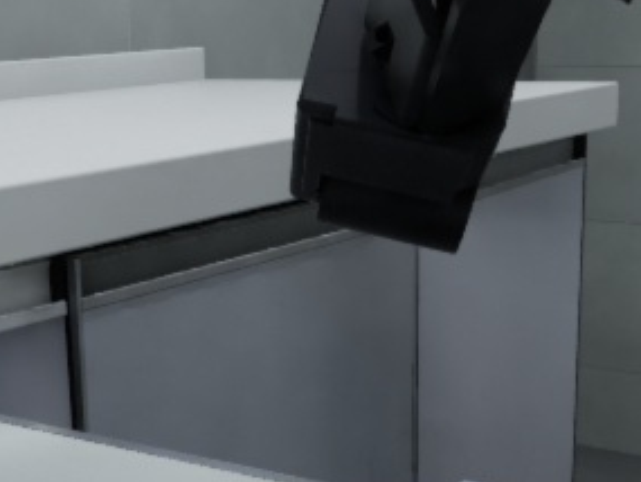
Q1. What is the Euclidean distance between the spot at pixel (x=183, y=3) and the spot at pixel (x=563, y=95)?
a: 62.9 cm b: 270.3 cm c: 130.3 cm
A1. a

Q2. What is the Euclidean distance between the spot at pixel (x=118, y=275) and the spot at pixel (x=230, y=52)?
a: 179.1 cm b: 63.9 cm c: 107.0 cm d: 299.7 cm
A2. c

Q3. What is the Euclidean distance between the spot at pixel (x=378, y=64) and the spot at pixel (x=275, y=320)?
a: 58.8 cm b: 40.3 cm
A3. b

Q4. What's the camera's distance to the spot at pixel (x=210, y=264)?
a: 50.3 cm b: 25.7 cm c: 13.1 cm d: 98.3 cm
A4. d

Q5. Which one is farther, camera-wise: the spot at pixel (x=183, y=3) or the spot at pixel (x=118, y=275)?
a: the spot at pixel (x=118, y=275) b: the spot at pixel (x=183, y=3)
A5. b

